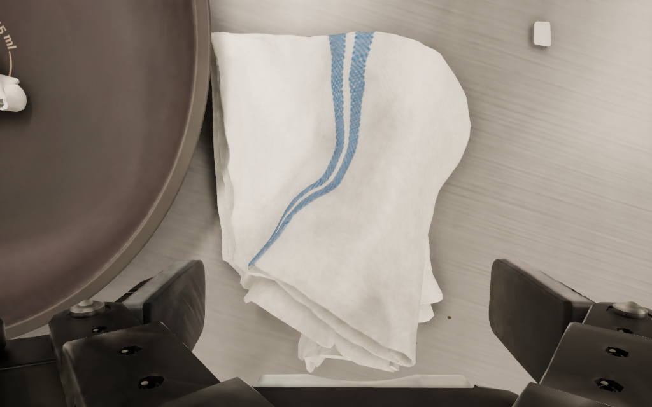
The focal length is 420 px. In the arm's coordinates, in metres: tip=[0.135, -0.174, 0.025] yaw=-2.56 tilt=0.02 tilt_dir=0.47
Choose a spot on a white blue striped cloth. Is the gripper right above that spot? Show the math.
White blue striped cloth: pixel (337, 261)
Spot straight below the gripper: (344, 261)
Offset right in the image ≈ -0.002 m
Offset up in the image ≈ 0.000 m
Image right, in the arm's axes = (cos(yaw), sin(yaw)) = (cos(-2.56), sin(-2.56)) = (-0.836, -0.549)
Image up, in the arm's axes = (-sin(yaw), cos(yaw)) = (0.549, -0.836)
Move = offset right × image right + offset up × image up = -0.002 × (-0.836, -0.549) + 0.000 × (0.549, -0.836) = (0.002, 0.001) m
New position = tip + move = (0.135, -0.174) + (0.002, 0.001) = (0.137, -0.173) m
Length of the move = √(0.002² + 0.001²) = 0.002 m
Lined up (within 0.02 m)? 0.002 < 0.02, so yes
